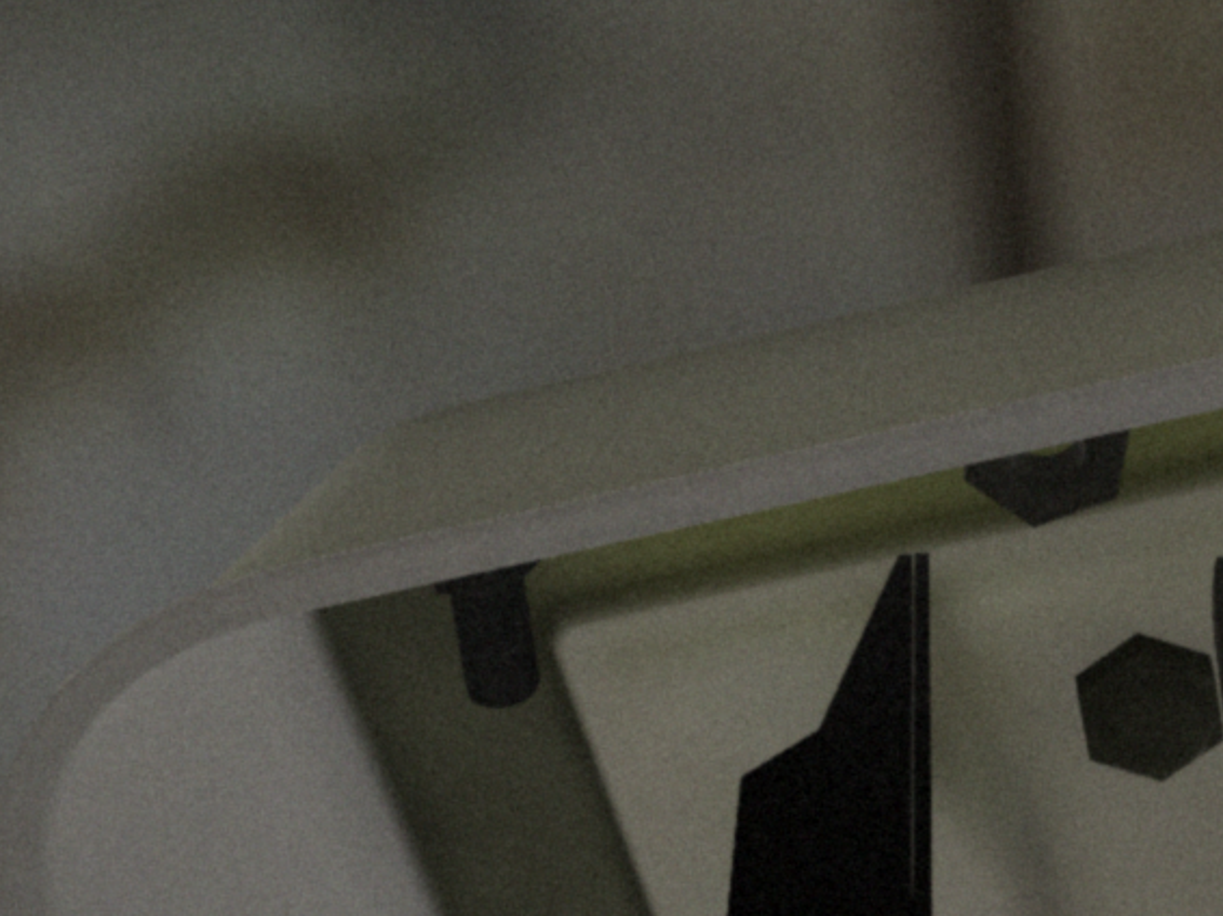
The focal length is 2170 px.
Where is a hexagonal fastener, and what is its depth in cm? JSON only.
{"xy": [1139, 729], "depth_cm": 20.1}
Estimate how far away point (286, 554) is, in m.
0.165
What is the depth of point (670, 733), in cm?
21.1
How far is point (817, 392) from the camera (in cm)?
17.2
